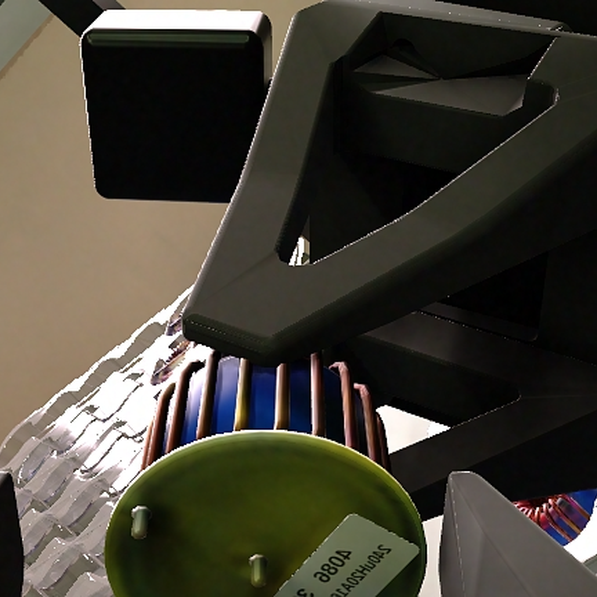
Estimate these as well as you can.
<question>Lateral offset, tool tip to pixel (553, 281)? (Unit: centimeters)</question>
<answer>Right 5.5 cm</answer>
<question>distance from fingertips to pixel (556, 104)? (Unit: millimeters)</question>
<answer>75 mm</answer>
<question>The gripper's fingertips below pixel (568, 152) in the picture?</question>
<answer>Yes</answer>
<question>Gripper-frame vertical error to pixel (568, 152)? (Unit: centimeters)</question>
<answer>Up 2.5 cm</answer>
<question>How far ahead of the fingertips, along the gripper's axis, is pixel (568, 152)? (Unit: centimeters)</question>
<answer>4.3 cm</answer>
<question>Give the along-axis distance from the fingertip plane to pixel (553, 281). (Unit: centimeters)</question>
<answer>7.0 cm</answer>
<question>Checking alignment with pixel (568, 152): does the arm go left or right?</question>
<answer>Right</answer>
